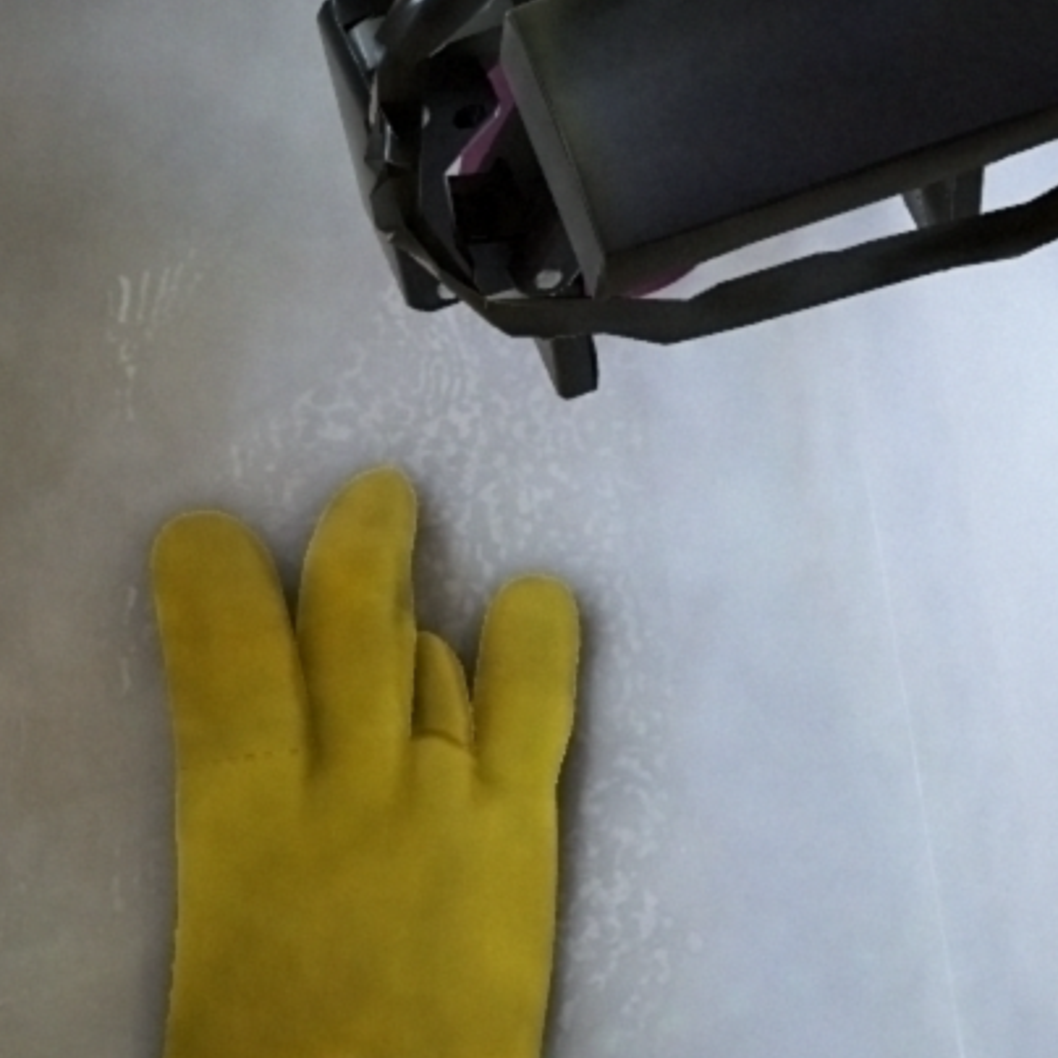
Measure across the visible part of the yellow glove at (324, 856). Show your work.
Actual span ≈ 9.3 cm
Edges: (175, 852), (557, 864)
Apparent span = √((557 − 175)² + (864 − 852)²) = 382 px
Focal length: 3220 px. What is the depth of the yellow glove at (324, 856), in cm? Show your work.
Depth = focal length × actual span / apparent span = 3220 × 9.3 / 382 = 78.4 cm
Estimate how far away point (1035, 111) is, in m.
0.424
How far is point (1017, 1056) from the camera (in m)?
0.751
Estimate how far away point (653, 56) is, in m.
0.420
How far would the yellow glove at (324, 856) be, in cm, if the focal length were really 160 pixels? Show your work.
Depth = focal length × actual span / apparent span = 160 × 9.3 / 382 = 3.9 cm
